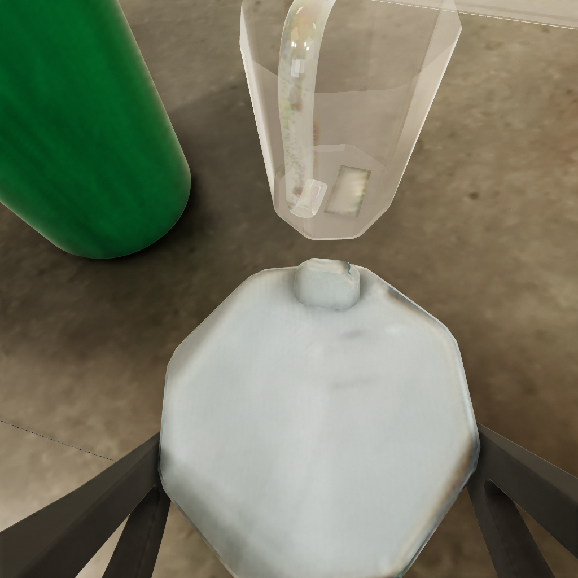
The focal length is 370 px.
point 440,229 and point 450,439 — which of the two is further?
point 440,229

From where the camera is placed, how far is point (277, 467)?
0.305 feet

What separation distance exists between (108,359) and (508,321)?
0.208 m

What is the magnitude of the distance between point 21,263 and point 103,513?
0.660 feet

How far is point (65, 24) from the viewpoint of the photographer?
120 millimetres

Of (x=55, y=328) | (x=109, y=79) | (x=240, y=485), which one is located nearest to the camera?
(x=240, y=485)

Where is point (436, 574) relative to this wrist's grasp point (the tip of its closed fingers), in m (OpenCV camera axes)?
(0.053, 0.072, 0.045)

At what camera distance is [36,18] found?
11.3 centimetres

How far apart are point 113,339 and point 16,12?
0.464 ft

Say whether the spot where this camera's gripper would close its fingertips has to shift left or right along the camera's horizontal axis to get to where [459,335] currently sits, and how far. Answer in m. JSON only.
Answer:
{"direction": "right", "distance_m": 0.080}

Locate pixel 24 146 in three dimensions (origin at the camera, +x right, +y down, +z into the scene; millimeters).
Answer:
(-97, -52, 137)

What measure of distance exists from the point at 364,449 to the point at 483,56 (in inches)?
11.80

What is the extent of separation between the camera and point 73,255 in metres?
0.221

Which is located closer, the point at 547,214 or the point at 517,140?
the point at 547,214

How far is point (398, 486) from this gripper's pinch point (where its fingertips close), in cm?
2.6

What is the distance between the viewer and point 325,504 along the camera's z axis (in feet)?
0.292

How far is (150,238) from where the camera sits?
0.697 feet

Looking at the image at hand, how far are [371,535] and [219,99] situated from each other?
0.894 ft

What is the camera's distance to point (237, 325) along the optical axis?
4.28 inches

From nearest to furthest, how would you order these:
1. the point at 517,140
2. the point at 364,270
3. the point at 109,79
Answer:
the point at 364,270 < the point at 109,79 < the point at 517,140

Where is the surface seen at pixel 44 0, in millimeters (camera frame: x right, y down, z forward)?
(-73, -86, 112)

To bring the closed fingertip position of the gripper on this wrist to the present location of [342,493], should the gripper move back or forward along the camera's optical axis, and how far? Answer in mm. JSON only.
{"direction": "back", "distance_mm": 18}

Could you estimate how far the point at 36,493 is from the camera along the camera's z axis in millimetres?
172

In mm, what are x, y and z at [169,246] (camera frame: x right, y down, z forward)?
(-71, -25, 220)

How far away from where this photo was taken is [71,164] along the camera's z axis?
0.151m

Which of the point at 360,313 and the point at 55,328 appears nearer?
the point at 360,313

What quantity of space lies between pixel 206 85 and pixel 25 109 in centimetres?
17.2
